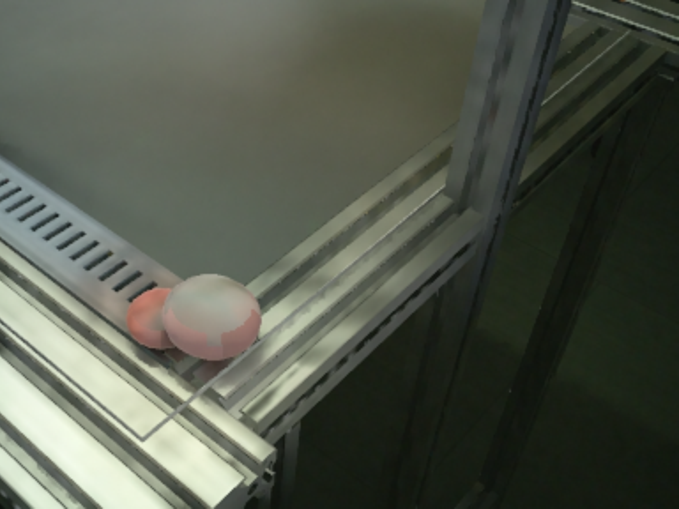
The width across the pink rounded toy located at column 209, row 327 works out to 37 millimeters.
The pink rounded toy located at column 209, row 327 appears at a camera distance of 379 millimeters.
